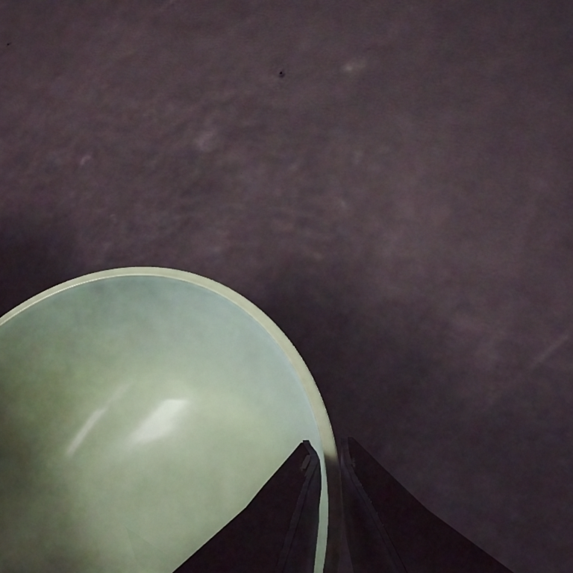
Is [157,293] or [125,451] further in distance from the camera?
[125,451]

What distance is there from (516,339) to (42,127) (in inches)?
11.53

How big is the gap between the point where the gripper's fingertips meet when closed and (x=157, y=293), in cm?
7.2

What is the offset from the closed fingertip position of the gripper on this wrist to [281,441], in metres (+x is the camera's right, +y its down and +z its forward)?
(-0.012, 0.006, 0.037)

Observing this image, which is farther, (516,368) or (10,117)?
(10,117)

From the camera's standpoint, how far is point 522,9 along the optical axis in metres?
0.270

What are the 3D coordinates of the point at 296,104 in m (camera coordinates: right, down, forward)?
(0.005, -0.096, 0.279)

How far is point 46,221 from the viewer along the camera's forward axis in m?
0.285

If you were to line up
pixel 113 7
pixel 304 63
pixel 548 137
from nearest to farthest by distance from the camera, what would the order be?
pixel 548 137 → pixel 304 63 → pixel 113 7

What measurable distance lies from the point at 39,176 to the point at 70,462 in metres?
0.184

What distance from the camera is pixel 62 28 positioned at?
37.3 centimetres

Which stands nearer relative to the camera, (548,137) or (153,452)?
(153,452)

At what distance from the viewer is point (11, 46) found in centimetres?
37.9

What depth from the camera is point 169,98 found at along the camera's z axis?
0.307 metres

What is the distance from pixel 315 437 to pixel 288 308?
8.8 cm

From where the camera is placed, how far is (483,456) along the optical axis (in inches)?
7.02

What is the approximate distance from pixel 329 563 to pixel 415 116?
0.683 feet

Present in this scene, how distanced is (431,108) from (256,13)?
5.47 inches

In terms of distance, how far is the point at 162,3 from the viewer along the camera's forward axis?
356mm

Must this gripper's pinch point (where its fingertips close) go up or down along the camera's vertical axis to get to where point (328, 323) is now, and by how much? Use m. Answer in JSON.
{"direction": "up", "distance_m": 0.027}

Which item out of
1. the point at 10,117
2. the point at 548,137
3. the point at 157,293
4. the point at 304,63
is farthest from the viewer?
the point at 10,117

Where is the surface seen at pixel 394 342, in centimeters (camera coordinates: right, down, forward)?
(4.2, 2.1, 20.5)

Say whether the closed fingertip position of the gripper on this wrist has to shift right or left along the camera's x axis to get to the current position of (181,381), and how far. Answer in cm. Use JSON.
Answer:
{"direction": "left", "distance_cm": 4.7}

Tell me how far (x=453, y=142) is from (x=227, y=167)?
110 mm

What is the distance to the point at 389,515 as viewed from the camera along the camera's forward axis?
88 millimetres

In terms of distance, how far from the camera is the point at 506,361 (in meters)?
0.191

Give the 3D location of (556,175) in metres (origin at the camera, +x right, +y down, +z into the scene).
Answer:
(0.113, -0.046, 0.221)
